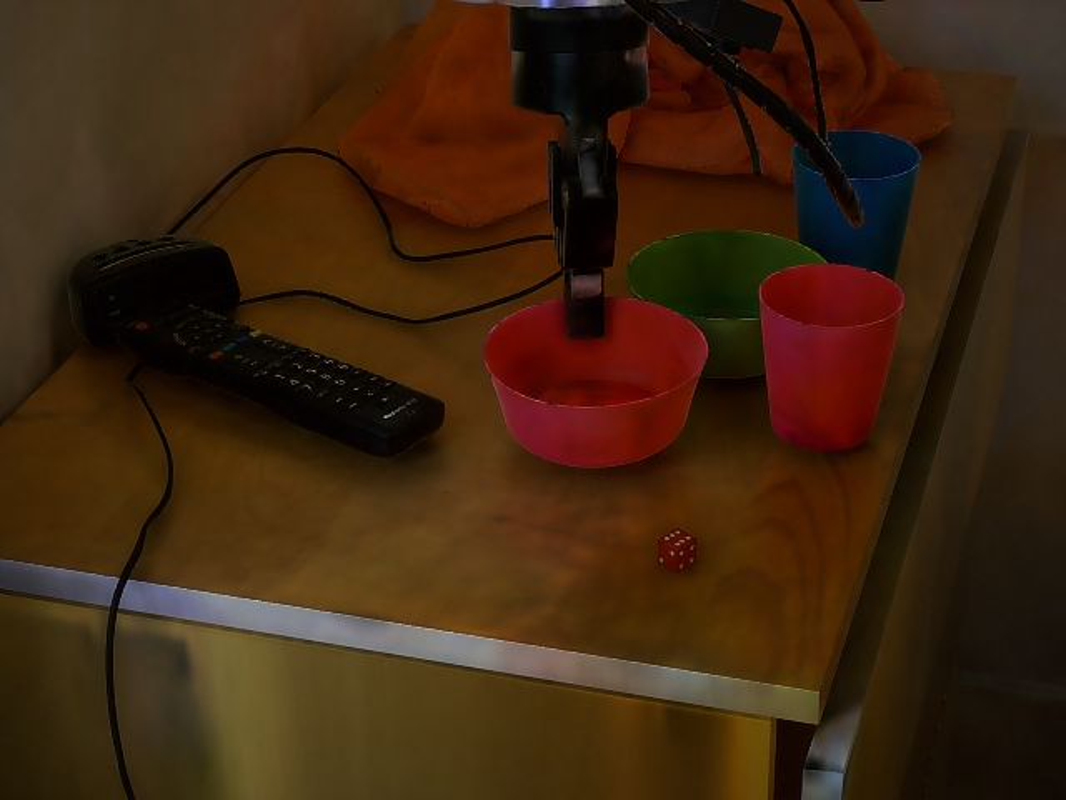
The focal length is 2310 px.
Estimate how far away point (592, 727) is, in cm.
110.1
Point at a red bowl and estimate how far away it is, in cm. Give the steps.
Pixel: (537, 385)
Opposite edges: (494, 389), (701, 374)
Size in pixels = sqrt((701 - 494)^2 + (389 - 374)^2) = 208 px
Real size ≈ 10.8 cm
Depth = focal length * real size / size in pixels = 2310 * 10.8 / 208 = 119.9 cm
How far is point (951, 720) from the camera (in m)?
1.999
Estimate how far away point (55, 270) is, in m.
1.368
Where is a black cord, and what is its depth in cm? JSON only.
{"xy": [129, 789], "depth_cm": 114.0}
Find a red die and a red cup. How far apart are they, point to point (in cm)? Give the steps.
Red die: at (680, 557), depth ≈ 113.3 cm
Red cup: at (825, 387), depth ≈ 120.3 cm
Difference across the image ≈ 11.6 cm
Depth difference = 120.3 - 113.3 = 7.0 cm
Total distance = sqrt(difference across the image^2 + depth difference^2) = sqrt(11.6^2 + 7.0^2) = 13.5 cm
